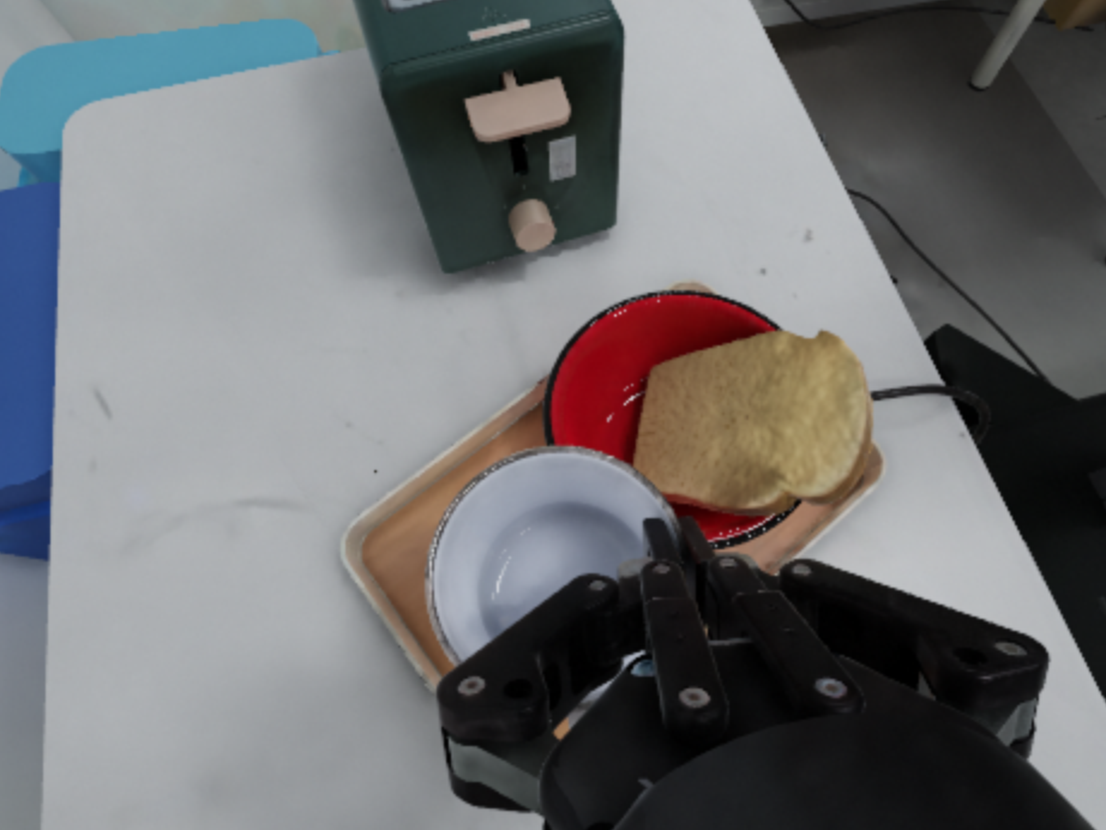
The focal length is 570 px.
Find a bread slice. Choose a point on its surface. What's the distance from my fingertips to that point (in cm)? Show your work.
Where the fingertips would meet: at (671, 546), depth: about 20.8 cm
Bread slice: at (747, 397), depth: about 31.6 cm
Ahead = object depth - fingertip depth = 31.6 - 20.8 = 10.8 cm
Right of the fingertips: about 6.0 cm
Down from the fingertips: about -6.6 cm
Total distance = sqrt(ahead^2 + right^2 + down^2) = sqrt(10.8^2 + 6.0^2 + (-6.6)^2) = 14.0 cm
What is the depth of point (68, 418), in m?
0.397
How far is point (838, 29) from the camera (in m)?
1.233
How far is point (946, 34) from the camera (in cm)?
122.3
